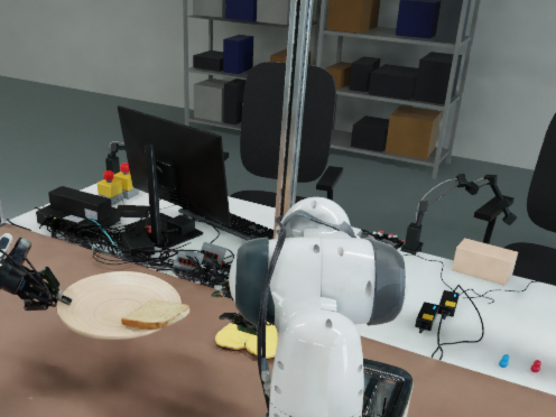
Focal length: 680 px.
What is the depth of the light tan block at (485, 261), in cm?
209.7
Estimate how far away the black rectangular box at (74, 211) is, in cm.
250.3
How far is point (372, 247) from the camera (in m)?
0.827
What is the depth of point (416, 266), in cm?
230.9
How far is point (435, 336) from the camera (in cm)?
194.0
